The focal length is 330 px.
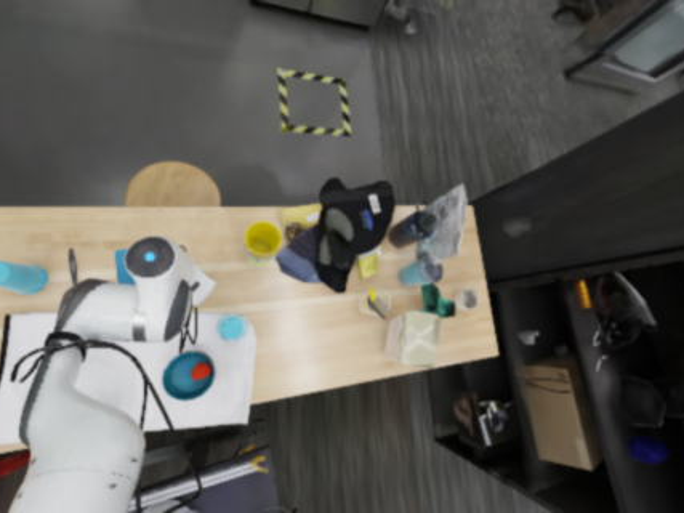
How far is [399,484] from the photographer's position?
2.04 m

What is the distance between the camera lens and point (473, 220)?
1.30m

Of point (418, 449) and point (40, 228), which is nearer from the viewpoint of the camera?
point (40, 228)

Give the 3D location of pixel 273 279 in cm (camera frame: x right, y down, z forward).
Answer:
(-21.4, 7.3, 104.8)

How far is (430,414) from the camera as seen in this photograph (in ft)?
7.16

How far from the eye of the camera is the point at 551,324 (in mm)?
1621

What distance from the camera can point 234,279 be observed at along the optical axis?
101.7cm

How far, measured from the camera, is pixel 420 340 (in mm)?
973

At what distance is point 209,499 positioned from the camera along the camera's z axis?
0.94m

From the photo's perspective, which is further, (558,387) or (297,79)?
(297,79)

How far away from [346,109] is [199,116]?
1003mm

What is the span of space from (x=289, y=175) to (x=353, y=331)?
4.681ft

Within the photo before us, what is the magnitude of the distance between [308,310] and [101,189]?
156.0 cm

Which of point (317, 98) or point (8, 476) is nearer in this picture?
point (8, 476)

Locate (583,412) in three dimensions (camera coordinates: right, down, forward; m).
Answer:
(0.992, 0.640, 1.298)

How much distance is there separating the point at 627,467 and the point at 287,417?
1562 mm

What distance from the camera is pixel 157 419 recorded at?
89.6 centimetres

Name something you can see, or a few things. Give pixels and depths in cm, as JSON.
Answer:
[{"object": "container", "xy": [391, 339], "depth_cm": 106.2}, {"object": "blue cloth", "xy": [303, 254], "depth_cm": 107.0}, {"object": "dark water bottle", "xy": [407, 230], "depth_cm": 104.3}]
